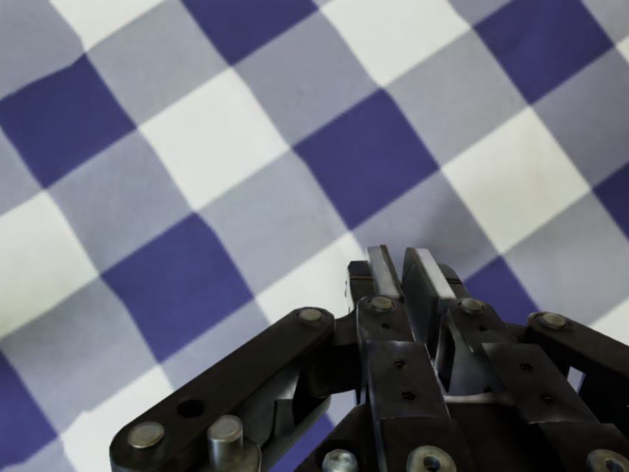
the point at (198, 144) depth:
7.8 inches.
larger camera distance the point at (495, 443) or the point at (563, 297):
The point at (563, 297).
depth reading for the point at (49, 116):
7.8 inches.
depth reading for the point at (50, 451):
7.2 inches.
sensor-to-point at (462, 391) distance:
4.5 inches.
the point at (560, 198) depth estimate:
7.6 inches.
